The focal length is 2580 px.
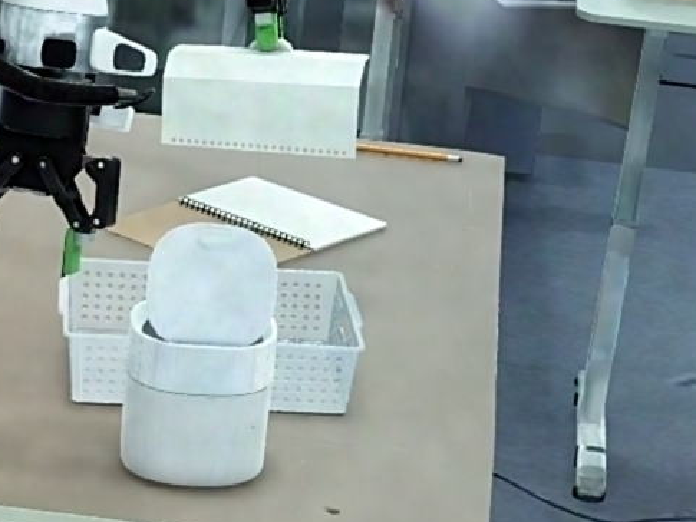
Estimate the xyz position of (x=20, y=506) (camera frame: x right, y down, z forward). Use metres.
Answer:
(-0.287, 0.216, 2.257)

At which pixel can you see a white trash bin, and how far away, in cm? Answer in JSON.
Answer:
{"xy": [181, 395], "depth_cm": 229.0}

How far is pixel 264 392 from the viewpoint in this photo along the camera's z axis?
7.620 ft

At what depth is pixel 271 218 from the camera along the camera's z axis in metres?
3.026

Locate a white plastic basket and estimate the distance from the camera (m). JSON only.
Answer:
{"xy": [319, 364], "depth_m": 2.486}

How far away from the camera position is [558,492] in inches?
179.82

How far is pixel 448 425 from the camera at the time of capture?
8.267 ft

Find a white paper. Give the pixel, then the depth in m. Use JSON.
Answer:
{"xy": [303, 91], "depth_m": 2.701}

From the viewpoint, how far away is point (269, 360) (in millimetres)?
2315

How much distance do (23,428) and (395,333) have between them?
48.5 centimetres

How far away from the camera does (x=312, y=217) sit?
304.5 cm

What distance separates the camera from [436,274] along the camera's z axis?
2919 mm

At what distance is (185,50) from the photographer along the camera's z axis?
9.016 feet

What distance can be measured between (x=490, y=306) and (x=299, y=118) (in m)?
0.317

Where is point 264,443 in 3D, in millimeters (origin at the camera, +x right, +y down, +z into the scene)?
(-77, 168, 2368)
